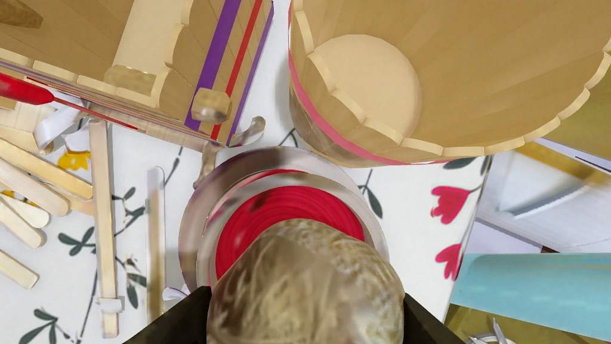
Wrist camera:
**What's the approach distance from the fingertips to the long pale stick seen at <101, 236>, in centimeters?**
6.3 cm

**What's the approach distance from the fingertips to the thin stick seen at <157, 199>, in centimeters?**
7.4 cm

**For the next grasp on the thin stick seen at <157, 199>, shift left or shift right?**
left

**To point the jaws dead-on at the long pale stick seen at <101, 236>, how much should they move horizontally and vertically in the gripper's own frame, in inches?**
left by 4.0 in, then down by 0.7 in

